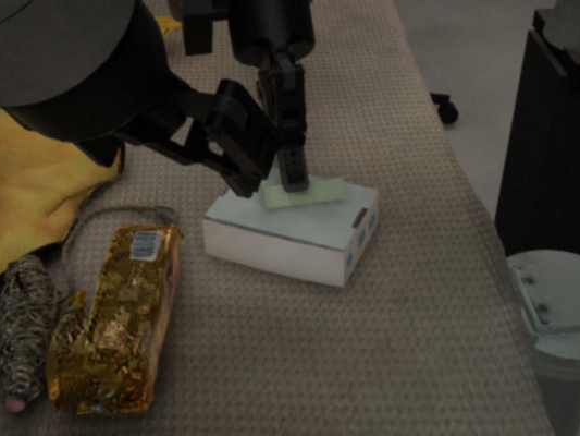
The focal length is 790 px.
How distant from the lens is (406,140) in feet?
2.759

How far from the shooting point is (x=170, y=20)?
1.005 meters

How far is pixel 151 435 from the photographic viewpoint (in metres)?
0.540

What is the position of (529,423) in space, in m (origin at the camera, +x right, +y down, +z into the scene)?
(0.167, 0.143, 0.542)

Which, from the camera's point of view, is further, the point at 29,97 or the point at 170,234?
the point at 170,234

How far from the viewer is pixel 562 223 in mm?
1103

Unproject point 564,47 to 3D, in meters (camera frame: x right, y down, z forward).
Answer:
(0.343, -0.213, 0.973)

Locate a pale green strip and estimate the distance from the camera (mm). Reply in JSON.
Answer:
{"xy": [323, 193], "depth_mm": 684}

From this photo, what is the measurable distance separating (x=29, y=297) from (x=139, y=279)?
0.082m

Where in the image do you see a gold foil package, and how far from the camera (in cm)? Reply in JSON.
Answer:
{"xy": [128, 295], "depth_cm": 58.1}

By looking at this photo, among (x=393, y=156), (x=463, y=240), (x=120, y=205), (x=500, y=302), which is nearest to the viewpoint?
(x=500, y=302)

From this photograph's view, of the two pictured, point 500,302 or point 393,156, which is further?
point 393,156

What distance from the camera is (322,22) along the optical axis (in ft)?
3.599

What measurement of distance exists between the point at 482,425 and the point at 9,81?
0.398m

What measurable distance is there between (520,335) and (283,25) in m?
0.321

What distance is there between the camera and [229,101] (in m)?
0.350

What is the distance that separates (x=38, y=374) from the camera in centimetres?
55.8

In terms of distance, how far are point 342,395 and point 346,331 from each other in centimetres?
6.4

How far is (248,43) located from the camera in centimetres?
67.3
